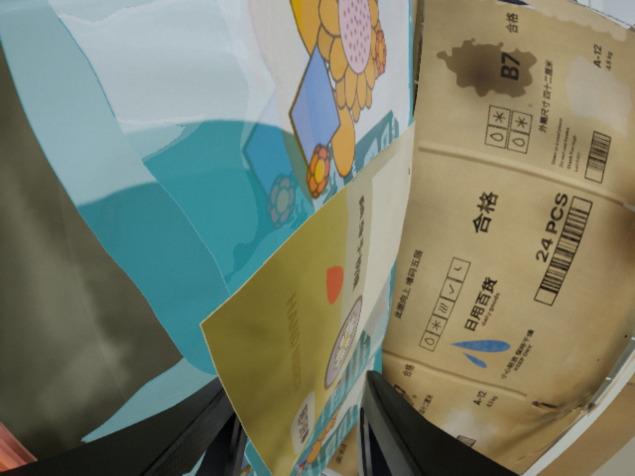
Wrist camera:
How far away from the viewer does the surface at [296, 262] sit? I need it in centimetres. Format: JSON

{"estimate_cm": 6.2}

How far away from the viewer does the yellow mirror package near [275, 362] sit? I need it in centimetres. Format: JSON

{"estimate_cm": 6.2}

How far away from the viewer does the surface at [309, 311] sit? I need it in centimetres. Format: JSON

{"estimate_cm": 7.4}

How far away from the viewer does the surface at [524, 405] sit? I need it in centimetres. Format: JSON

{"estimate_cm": 23.5}

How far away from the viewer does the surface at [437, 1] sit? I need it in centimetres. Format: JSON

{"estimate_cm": 19.8}

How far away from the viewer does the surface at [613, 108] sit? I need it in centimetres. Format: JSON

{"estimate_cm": 13.7}

